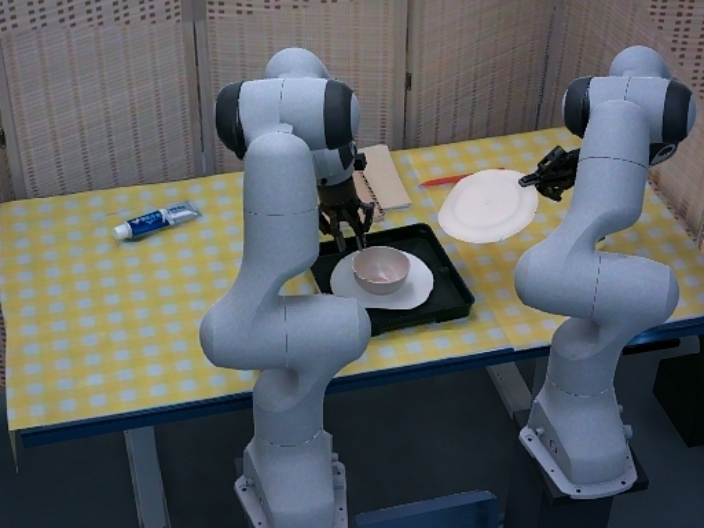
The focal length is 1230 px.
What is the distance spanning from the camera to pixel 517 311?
2.434 metres

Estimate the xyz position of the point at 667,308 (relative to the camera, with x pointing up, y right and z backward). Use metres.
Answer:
(-0.069, 0.485, -1.898)

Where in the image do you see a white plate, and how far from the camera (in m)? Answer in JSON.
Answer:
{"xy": [475, 202], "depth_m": 2.437}

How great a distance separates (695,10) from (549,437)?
4.773 feet

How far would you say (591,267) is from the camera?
1908 mm

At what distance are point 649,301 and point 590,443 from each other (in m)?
0.286

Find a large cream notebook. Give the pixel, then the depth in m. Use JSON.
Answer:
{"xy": [389, 190], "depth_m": 2.733}

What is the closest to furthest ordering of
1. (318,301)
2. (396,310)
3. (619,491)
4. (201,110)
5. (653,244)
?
(318,301)
(619,491)
(396,310)
(653,244)
(201,110)

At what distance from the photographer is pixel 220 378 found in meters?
2.274

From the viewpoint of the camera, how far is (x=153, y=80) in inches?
111.64

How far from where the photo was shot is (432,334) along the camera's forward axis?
93.64 inches

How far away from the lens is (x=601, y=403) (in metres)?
2.051

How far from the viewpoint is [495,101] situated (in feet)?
10.381

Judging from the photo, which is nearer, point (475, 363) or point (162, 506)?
point (475, 363)

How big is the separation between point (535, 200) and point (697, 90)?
1.014 meters

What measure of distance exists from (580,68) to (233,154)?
937mm

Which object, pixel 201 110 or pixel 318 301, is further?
pixel 201 110

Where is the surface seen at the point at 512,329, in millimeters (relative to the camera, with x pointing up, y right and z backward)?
(-127, 311, -2392)

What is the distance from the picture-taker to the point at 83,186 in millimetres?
2866
